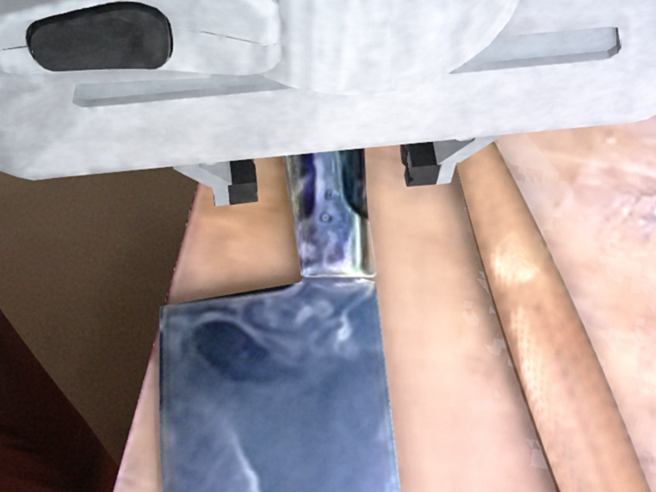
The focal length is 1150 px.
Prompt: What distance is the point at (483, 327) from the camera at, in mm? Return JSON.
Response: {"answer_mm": 402}

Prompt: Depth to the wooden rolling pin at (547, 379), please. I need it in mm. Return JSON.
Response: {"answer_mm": 368}

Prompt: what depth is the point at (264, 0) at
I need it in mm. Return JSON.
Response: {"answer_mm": 229}

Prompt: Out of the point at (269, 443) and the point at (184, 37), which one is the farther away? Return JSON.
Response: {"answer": "point at (269, 443)"}

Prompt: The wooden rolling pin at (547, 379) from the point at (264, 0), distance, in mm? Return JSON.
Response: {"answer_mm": 186}

